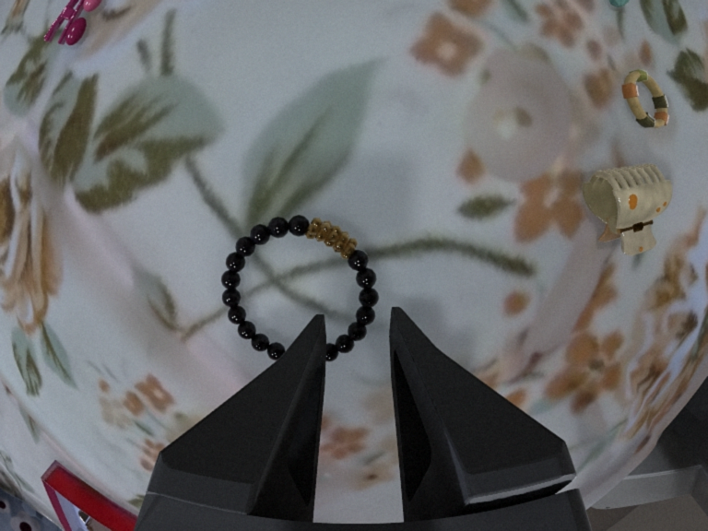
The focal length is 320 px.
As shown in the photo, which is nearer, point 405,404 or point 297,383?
point 297,383

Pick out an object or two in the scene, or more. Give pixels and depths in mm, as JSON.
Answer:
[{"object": "pink hair clip", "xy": [73, 36], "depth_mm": 86}, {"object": "black bead bracelet", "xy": [338, 245], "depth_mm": 113}, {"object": "striped beige ring", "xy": [641, 118], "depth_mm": 98}]

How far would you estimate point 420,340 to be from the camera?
0.081 meters

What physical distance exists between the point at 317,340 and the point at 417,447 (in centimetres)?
4.4

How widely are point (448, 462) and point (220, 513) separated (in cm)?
3.5

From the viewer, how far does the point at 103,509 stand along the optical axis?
0.582 ft

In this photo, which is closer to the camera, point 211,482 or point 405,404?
point 211,482

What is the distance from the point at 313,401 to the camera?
95 mm

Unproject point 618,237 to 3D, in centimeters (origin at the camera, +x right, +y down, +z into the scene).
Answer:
(12.4, -1.3, 11.7)

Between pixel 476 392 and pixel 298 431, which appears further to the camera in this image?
pixel 298 431

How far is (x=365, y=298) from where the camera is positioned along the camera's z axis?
0.119 meters

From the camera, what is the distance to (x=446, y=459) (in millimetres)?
45

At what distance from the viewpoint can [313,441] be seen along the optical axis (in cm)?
8.8

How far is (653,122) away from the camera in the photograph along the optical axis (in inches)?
3.76

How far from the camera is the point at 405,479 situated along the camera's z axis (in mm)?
79

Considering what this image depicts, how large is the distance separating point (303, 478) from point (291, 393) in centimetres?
4.1

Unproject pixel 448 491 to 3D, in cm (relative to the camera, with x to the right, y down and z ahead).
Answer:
(1.5, 3.7, 4.2)

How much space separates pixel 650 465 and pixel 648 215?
1.917 feet
